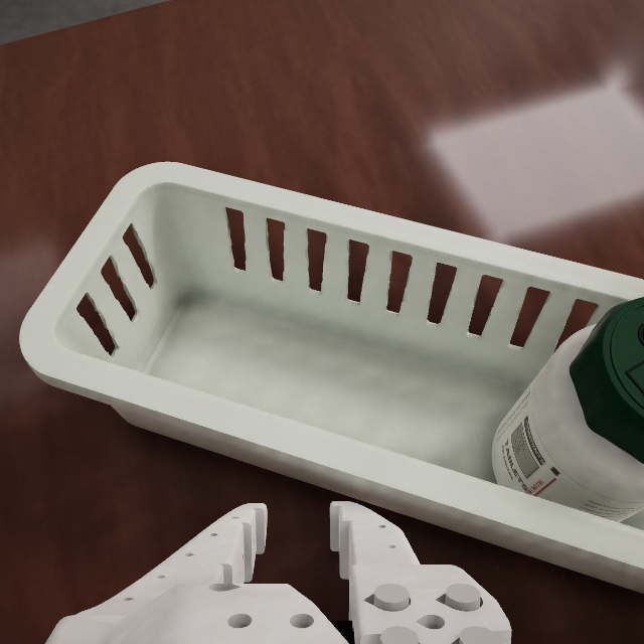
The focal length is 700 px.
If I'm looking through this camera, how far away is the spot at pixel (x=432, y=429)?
9.1 in
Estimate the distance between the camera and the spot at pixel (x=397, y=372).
9.6 in
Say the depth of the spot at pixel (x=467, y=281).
8.3 in
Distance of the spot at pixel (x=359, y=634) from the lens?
3.5 in
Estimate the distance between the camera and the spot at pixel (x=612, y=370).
6.0 in
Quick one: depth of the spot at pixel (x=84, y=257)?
8.0 in
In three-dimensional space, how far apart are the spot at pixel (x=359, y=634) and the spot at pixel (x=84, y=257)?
5.8 in
